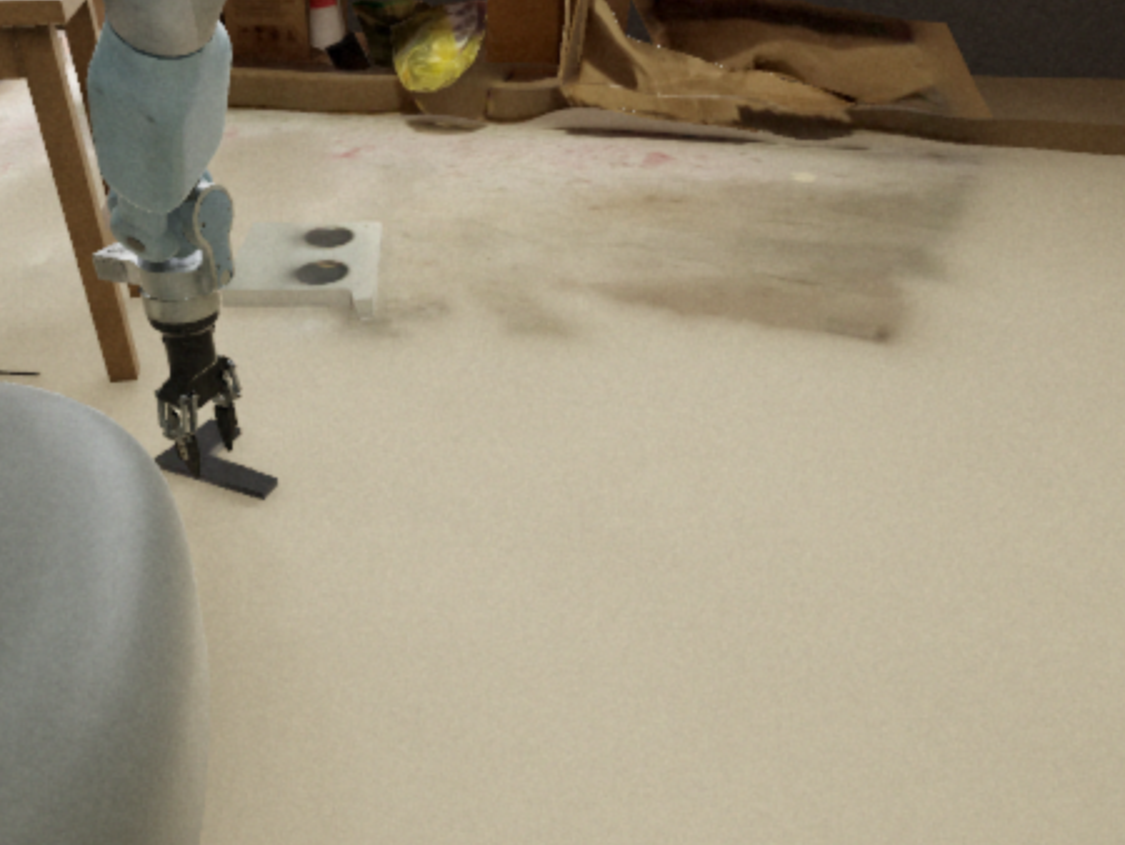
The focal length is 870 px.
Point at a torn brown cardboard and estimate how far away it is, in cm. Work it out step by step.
Location: (833, 48)
Endpoints: (565, 20), (962, 58)
Apparent span = sqrt((962 - 565)^2 + (58 - 20)^2) = 399 px
Actual span: about 92.9 cm
Distance from the camera = focal length * actual span / apparent span = 870 * 92.9 / 399 = 202.6 cm
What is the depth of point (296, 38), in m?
2.117
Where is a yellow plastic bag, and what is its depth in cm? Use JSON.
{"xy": [433, 66], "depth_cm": 196.0}
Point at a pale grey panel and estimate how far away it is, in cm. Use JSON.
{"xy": [341, 271], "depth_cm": 136.9}
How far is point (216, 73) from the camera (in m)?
0.629
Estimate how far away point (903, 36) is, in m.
2.040
